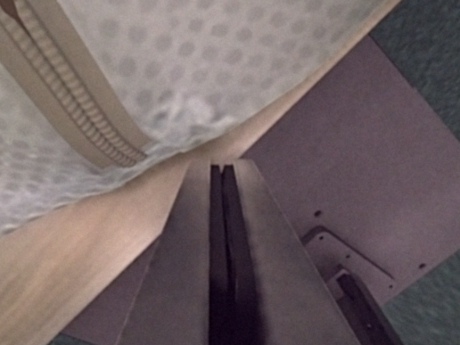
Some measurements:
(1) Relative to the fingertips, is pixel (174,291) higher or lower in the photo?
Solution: lower
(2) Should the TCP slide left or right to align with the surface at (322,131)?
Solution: right
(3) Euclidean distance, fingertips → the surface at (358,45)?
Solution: 36.8 cm
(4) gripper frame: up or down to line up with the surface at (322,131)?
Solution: down
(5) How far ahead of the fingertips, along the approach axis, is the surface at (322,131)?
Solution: 35.4 cm
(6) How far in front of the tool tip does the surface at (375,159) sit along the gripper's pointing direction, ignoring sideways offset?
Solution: 37.4 cm
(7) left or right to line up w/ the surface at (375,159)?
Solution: right
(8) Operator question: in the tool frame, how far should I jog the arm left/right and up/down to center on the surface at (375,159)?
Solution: 19.7 cm to the right and 9.2 cm down
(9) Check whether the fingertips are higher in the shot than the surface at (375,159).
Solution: no
